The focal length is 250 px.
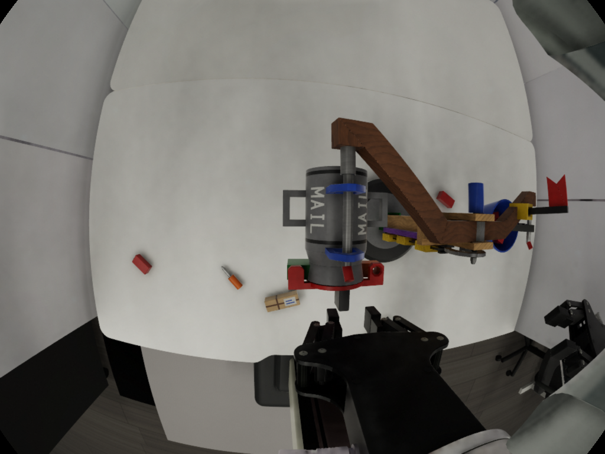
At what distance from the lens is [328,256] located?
0.18 metres

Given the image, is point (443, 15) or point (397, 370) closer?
point (397, 370)

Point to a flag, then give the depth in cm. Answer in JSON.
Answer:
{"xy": [556, 194], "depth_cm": 18.0}

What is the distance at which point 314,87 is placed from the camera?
1.492 ft

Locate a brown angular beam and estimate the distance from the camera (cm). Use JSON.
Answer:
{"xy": [353, 140], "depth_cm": 16.6}

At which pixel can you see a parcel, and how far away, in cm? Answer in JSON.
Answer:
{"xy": [288, 301], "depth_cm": 45.4}

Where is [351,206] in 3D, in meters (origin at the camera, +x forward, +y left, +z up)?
(0.172, -0.034, 0.015)

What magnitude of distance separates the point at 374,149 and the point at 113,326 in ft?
2.12

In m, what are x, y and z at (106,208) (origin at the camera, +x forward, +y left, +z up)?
(0.432, 0.429, 0.041)

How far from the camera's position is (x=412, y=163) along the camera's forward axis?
482 millimetres

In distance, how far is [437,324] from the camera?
0.51 meters

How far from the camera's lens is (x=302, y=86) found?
0.45 meters

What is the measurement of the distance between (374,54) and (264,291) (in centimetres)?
56.9

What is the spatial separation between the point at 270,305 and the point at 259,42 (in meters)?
0.55

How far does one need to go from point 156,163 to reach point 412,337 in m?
0.51

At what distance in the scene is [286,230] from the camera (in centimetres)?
46.9

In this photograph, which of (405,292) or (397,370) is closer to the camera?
(397,370)

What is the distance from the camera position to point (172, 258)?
0.45m

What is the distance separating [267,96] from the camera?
448 millimetres

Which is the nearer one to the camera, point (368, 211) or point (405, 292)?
point (368, 211)
